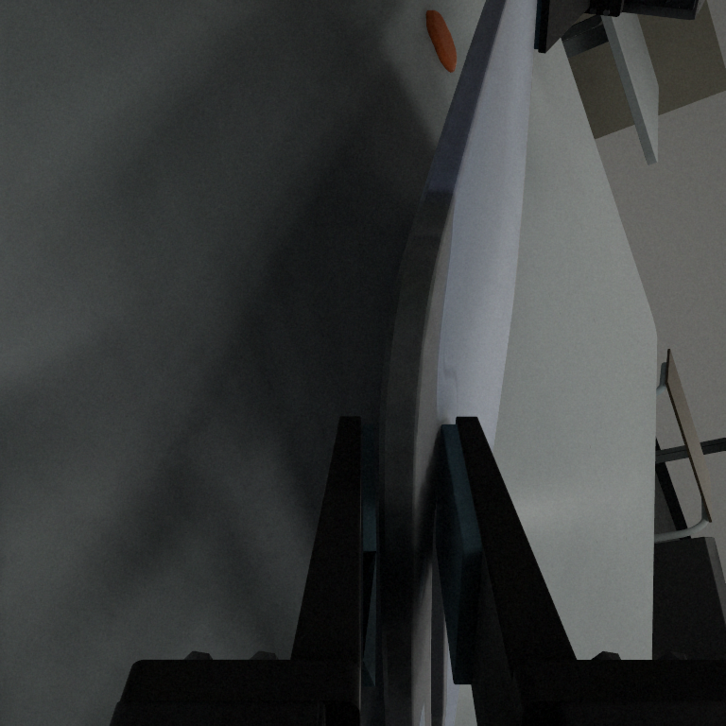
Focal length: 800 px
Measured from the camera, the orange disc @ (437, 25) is 54.9 centimetres away.
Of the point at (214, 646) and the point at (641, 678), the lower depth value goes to the point at (641, 678).
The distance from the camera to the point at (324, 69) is 37.4 centimetres.
